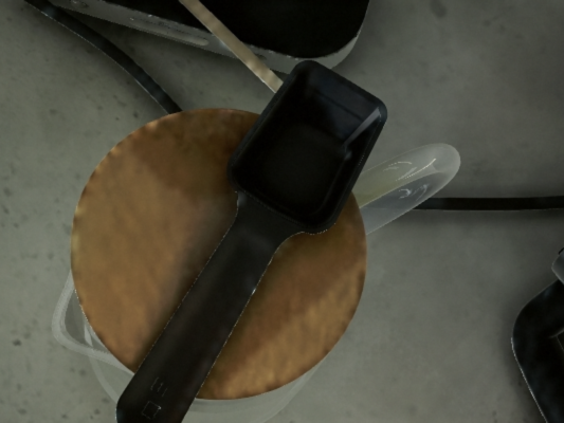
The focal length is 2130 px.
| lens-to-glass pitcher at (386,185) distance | 84.5 cm |
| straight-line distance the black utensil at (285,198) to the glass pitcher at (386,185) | 5.4 cm |
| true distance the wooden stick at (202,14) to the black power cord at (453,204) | 15.0 cm |
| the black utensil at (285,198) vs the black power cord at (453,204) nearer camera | the black utensil |
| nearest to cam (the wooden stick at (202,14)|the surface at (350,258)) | the surface at (350,258) |
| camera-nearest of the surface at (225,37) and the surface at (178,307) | the surface at (178,307) |
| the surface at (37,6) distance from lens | 102.3 cm |
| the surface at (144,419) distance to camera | 79.3 cm |
